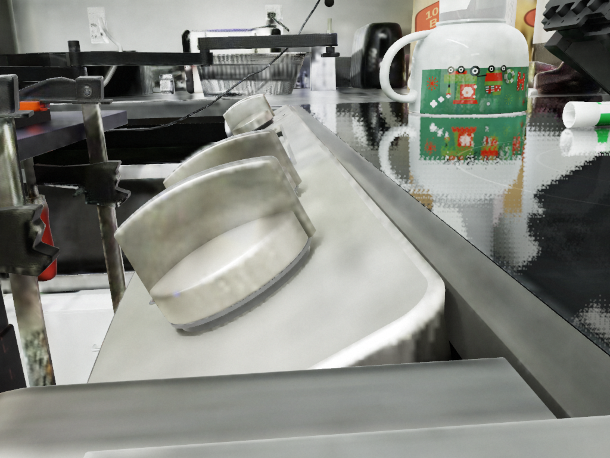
Prompt: Checking: how far is the white green cup seen at <448, 80> from my camera right now, in cm?
Response: About 55.0 centimeters

Prompt: Estimate, in the real 3D scene, the distance from the white green cup seen at <448, 80> to the surface at <406, 236>. (in cm)
Response: About 43.2 centimeters

Prompt: From where the camera sits, does the stove knob seen at <239, 124> lie nearer than the surface at <300, 266>? Write 1 for yes and 0 for no.
Response: 0

Prompt: Work out how far the surface at <195, 60> is from the camera's viewpoint. (in cm)
Response: About 100.3 centimeters

Prompt: Based on this photo, what's the distance between the surface at <27, 169> and the stove knob seen at <239, 124>, in cm?
Response: About 22.9 centimeters

Prompt: How much distance separates the camera from the surface at <507, 424>, in cm?
Response: About 6.9 centimeters

Prompt: whats closer to the camera the surface at <27, 169> or the surface at <406, 236>
Response: The surface at <406, 236>

